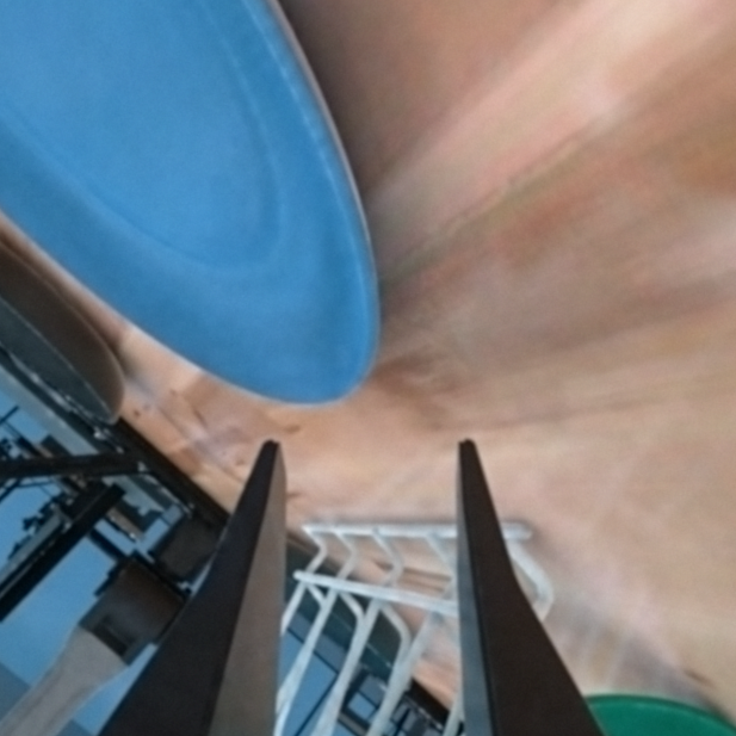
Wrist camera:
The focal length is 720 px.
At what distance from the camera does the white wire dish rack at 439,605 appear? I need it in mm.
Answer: 316 millimetres
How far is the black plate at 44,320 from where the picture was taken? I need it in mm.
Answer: 466 millimetres
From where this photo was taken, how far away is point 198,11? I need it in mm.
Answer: 157 millimetres
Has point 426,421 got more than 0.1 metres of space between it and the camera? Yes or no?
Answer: yes
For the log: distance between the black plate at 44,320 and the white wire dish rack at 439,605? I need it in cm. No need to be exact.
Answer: 31 centimetres
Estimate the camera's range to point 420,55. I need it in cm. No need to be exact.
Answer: 13 centimetres
